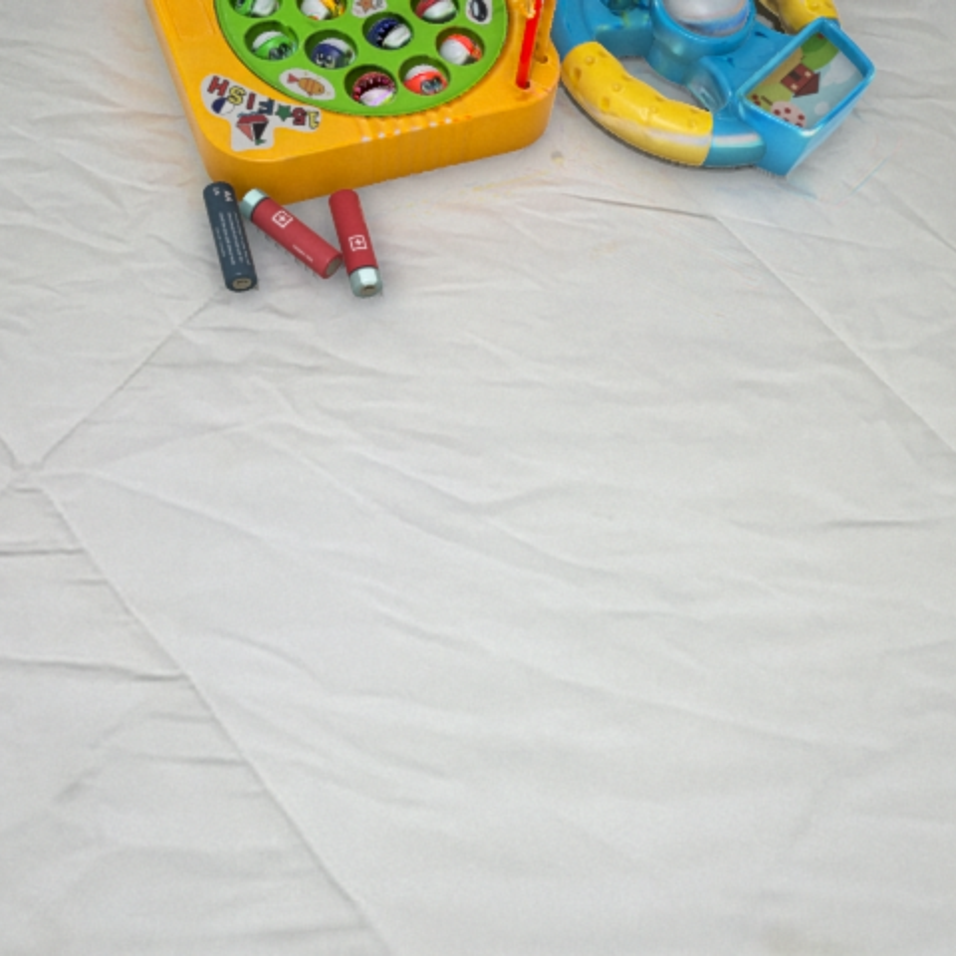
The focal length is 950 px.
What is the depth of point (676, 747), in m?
0.37
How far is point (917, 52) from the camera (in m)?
0.53
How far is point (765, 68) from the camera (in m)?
0.46
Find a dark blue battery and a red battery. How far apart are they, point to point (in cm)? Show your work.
Dark blue battery: at (224, 200), depth: about 41.3 cm
Red battery: at (287, 238), depth: about 41.3 cm
Difference across the image: about 3.2 cm
Depth difference = 41.3 - 41.3 = 0.0 cm
Straight-line distance = sqrt(difference across the image^2 + depth difference^2) = sqrt(3.2^2 + 0.0^2) = 3.2 cm
